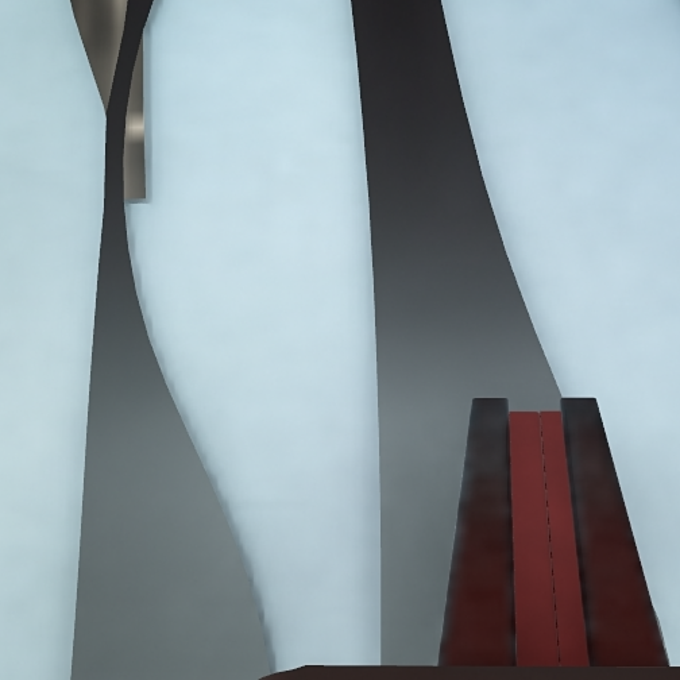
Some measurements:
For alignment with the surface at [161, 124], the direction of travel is left.
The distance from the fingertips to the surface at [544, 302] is 2.2 inches.
